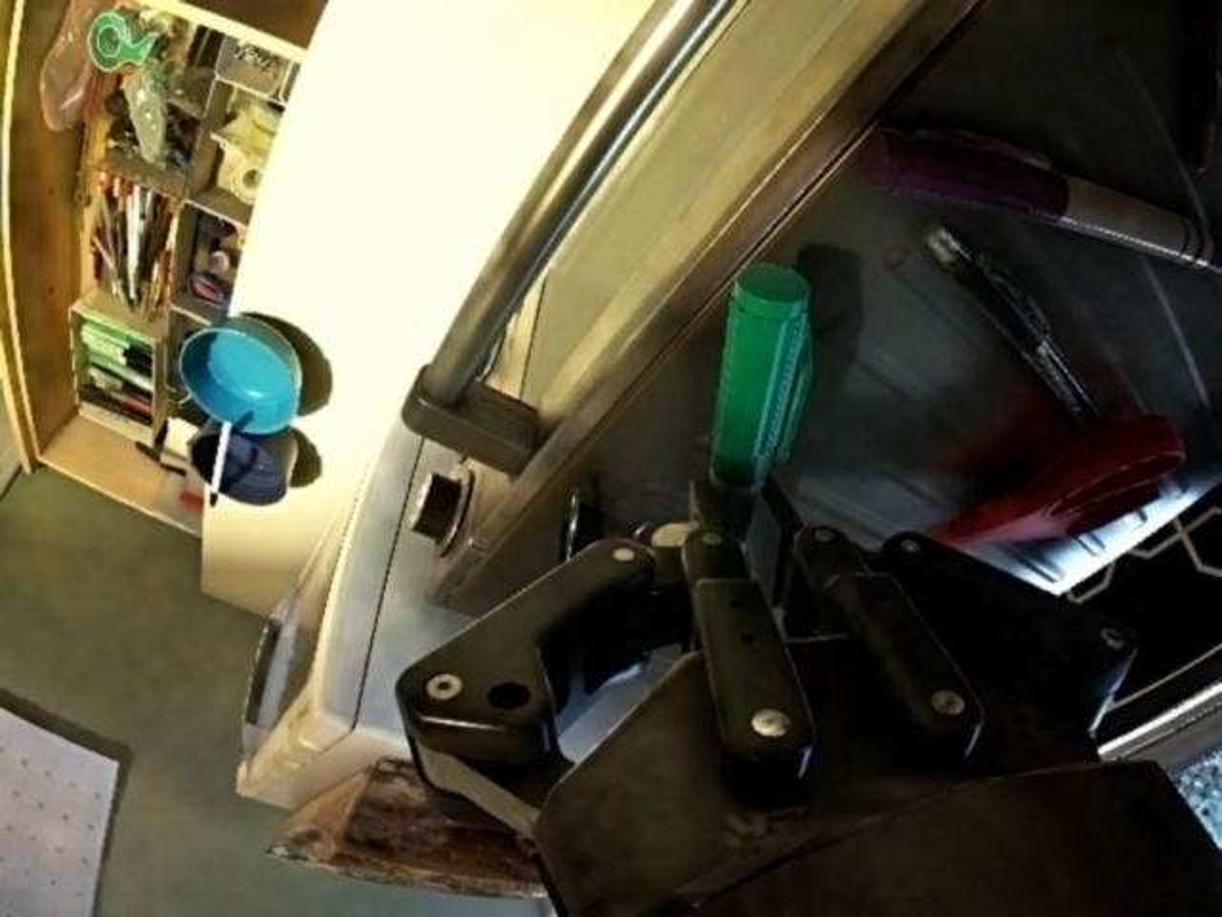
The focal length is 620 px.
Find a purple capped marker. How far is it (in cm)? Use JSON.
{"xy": [902, 157], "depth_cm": 11.3}
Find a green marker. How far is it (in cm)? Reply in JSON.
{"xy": [772, 356], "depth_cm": 11.7}
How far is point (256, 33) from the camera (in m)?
0.333
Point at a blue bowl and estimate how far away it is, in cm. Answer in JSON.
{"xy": [252, 354], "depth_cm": 47.5}
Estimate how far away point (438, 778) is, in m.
0.082
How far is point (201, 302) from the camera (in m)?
0.626
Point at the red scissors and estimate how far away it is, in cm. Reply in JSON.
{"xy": [1068, 501], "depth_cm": 19.3}
